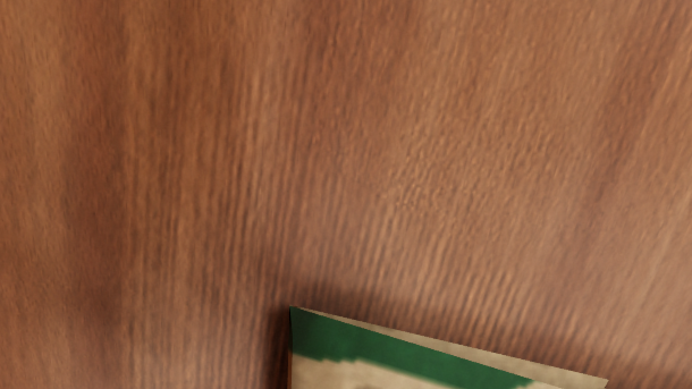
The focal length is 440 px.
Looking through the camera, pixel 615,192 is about 0.093 m away.
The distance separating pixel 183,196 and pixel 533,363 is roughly 0.086 m.
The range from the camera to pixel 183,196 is 0.093 m.
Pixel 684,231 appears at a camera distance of 0.096 m.
